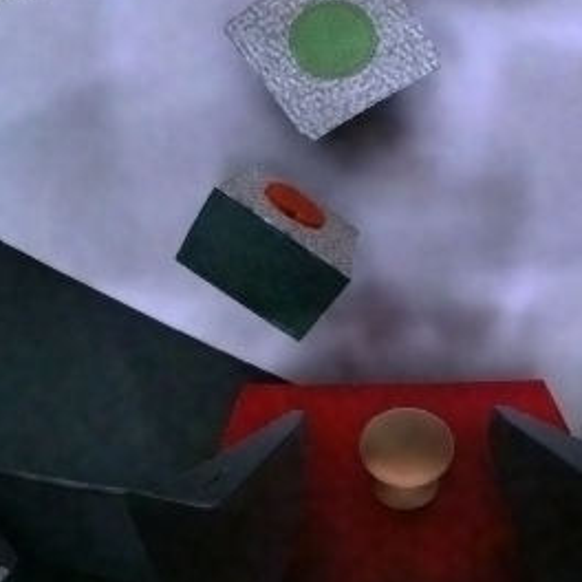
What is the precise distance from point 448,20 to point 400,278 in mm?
81

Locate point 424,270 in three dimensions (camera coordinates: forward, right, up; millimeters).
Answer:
(125, 42, 7)

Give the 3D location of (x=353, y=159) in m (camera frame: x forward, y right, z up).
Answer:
(0.114, 0.017, 0.038)

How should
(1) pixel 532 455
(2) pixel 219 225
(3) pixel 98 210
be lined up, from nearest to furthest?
(1) pixel 532 455
(2) pixel 219 225
(3) pixel 98 210

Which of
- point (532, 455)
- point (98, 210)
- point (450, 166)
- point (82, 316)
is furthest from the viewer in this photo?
point (82, 316)

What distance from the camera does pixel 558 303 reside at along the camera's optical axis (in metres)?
0.120

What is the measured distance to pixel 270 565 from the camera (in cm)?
6.9

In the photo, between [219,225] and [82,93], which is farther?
[82,93]

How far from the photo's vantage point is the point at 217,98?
4.42 inches

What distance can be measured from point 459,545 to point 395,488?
0.073 feet

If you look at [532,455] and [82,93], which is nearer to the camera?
[532,455]

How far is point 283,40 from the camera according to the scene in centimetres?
8.3

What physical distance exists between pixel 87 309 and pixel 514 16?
7.22 inches

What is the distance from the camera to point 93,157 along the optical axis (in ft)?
0.411

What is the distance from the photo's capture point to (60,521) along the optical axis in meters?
0.040

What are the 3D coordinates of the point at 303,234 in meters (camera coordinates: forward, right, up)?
(0.091, 0.003, 0.013)

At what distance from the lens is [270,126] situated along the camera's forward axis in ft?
0.373

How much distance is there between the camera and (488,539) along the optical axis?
78 millimetres

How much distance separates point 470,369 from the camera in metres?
0.138

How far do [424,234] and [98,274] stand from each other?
0.382 ft

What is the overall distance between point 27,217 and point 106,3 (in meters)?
0.082

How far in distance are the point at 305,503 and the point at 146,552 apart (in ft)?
0.231
